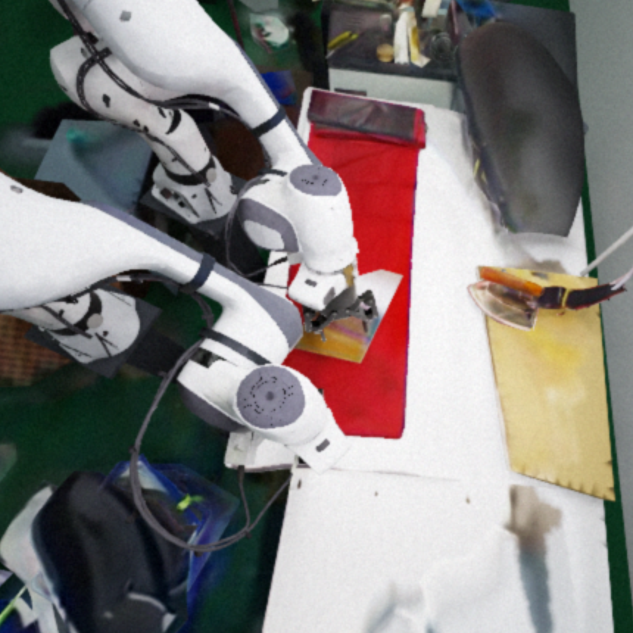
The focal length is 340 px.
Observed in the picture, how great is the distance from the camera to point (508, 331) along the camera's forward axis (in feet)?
2.66

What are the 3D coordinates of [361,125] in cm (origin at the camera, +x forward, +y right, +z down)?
(113.4, 17.8, -56.5)

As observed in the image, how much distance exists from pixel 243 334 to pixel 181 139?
2.051ft

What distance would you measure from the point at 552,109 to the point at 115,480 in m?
1.73

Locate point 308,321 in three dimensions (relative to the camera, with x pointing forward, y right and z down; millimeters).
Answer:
(691, 6, 21)

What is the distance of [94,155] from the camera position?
5.629 ft

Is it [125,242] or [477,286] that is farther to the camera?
[477,286]

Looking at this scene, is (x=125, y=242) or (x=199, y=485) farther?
(x=199, y=485)

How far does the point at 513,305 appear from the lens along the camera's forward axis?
793mm

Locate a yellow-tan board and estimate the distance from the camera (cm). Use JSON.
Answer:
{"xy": [566, 398], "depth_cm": 70.7}

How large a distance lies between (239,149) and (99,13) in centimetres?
110.1

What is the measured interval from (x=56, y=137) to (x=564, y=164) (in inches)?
74.95

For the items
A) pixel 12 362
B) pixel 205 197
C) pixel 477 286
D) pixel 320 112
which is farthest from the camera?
pixel 12 362

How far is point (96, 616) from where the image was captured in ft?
3.54

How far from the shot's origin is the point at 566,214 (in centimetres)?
75.7

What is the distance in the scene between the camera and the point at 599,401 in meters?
0.69

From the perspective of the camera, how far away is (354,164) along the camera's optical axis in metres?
1.11

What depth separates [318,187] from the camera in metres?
0.49
